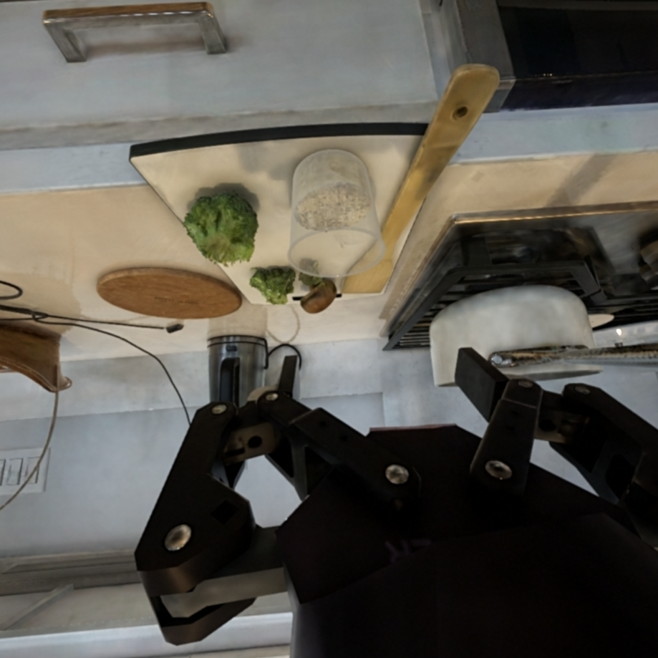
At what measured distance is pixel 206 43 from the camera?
0.935 ft

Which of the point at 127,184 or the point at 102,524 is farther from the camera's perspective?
the point at 102,524

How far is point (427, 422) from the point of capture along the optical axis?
0.781m

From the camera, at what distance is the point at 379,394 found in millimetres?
828

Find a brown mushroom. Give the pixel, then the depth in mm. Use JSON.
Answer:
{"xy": [311, 304], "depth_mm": 387}

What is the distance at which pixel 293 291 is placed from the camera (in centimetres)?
38.7

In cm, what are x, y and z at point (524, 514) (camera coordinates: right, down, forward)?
(4.5, 4.3, 6.6)

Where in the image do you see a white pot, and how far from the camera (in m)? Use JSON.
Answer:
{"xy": [525, 318], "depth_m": 0.329}

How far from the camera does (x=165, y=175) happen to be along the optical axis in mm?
219

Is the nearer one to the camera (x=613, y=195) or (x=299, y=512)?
(x=299, y=512)

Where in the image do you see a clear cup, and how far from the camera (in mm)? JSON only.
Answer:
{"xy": [335, 175], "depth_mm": 196}

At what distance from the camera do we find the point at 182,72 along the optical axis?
0.288 m

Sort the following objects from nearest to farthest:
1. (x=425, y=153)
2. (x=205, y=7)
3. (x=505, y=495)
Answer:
(x=505, y=495) < (x=425, y=153) < (x=205, y=7)

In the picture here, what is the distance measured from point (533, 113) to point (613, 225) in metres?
0.150

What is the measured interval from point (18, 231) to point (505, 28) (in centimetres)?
48.3

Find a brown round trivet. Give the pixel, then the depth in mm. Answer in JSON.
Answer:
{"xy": [123, 289], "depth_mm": 398}

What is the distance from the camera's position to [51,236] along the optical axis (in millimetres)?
296

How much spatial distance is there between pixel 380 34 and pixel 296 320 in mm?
433

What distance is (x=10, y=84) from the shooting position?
289mm

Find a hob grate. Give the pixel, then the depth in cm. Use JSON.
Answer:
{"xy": [584, 287], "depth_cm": 38.6}

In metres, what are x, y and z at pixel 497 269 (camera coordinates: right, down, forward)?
(0.184, -0.063, 0.321)

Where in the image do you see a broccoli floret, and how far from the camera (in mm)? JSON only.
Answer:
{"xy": [220, 230], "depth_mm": 229}

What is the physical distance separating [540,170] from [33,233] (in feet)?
1.496
